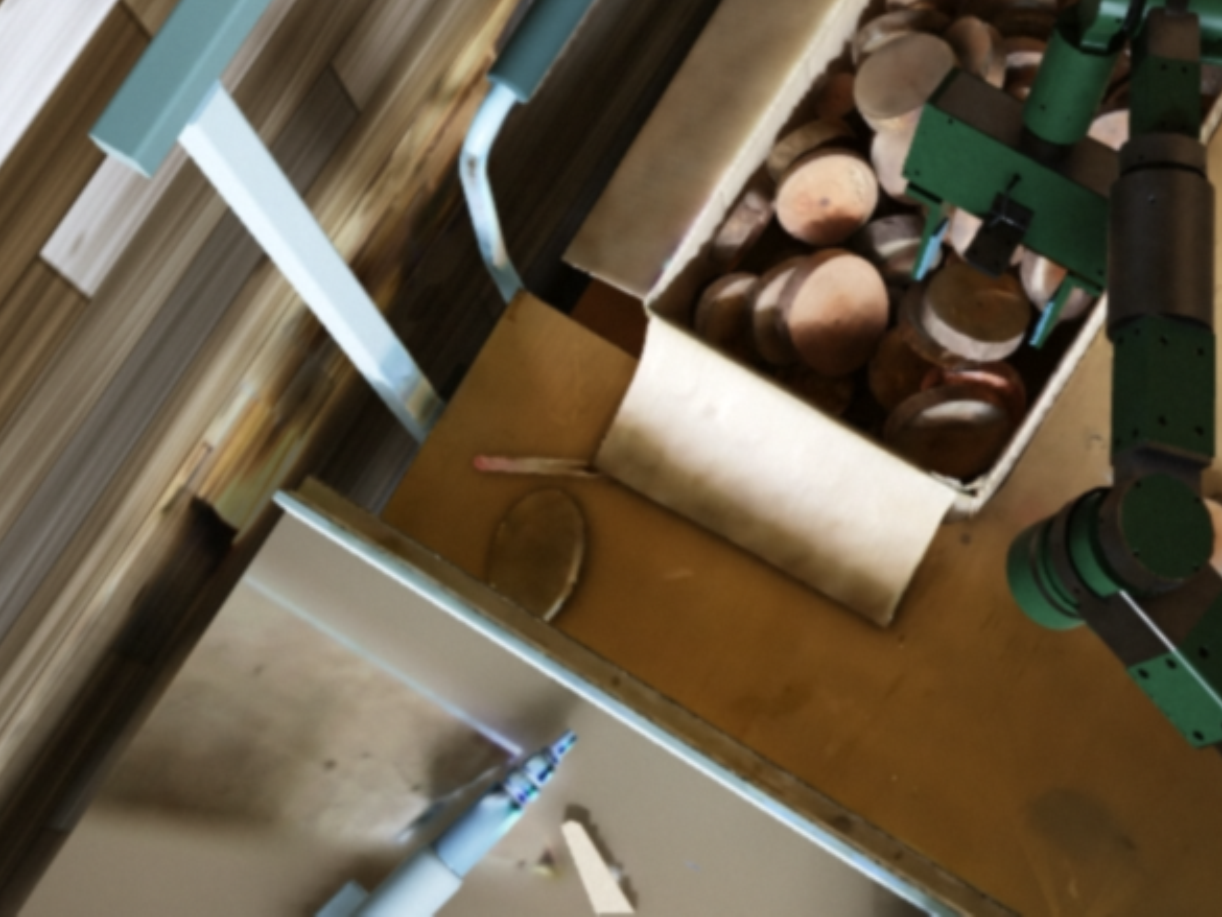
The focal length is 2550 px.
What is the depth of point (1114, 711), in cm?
170.8
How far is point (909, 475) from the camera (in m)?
1.685
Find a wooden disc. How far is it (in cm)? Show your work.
Location: (978, 303)
Endpoints: (925, 290), (1025, 330)
Span in pixels = √((1025 − 925)² + (330 − 290)²) = 108 px
True span ≈ 7.2 cm
Depth = focal length × true span ÷ span in pixels = 2550 × 7.2 ÷ 108 = 170.0 cm
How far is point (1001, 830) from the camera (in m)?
1.693
